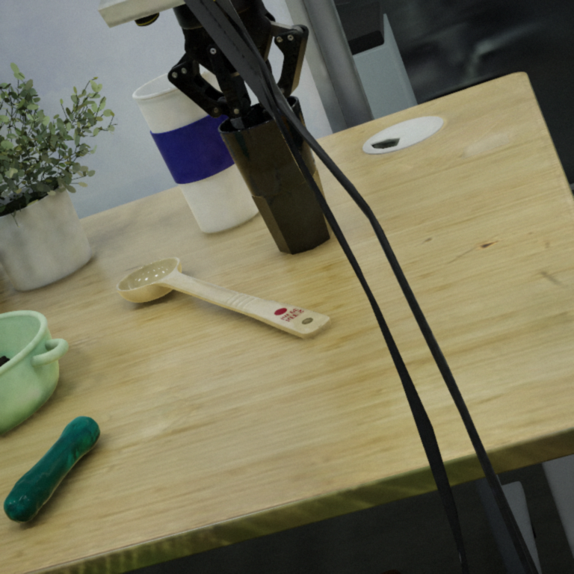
| Euclidean the teal green rod located at [51, 467]–the beige spoon located at [146, 285] | 0.29 metres. |
| pixel [393, 544] vs the beige spoon located at [146, 285] depth delta | 0.97 metres. |
| true distance the potted green plant located at [53, 241] to pixel [256, 92] | 0.74 metres. |
| the teal green rod located at [51, 467] range from camera | 0.86 metres. |
